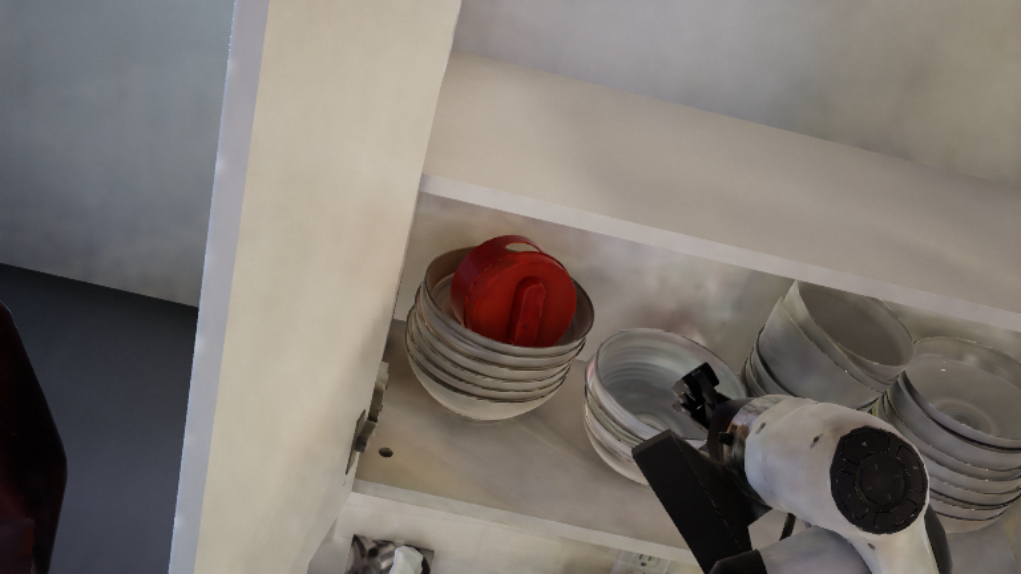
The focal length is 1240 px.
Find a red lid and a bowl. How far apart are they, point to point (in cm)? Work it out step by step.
Red lid: pixel (491, 288), depth ≈ 125.5 cm
Bowl: pixel (794, 352), depth ≈ 128.4 cm
Offset across the image ≈ 31.9 cm
Depth offset = 128.4 − 125.5 = 2.9 cm
Distance = √(offset across the image² + depth offset²) = √(31.9² + 2.9²) = 32.0 cm
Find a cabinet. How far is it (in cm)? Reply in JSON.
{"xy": [273, 350], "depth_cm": 78.9}
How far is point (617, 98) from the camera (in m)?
1.27
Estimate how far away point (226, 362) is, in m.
0.70
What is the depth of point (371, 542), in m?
1.67
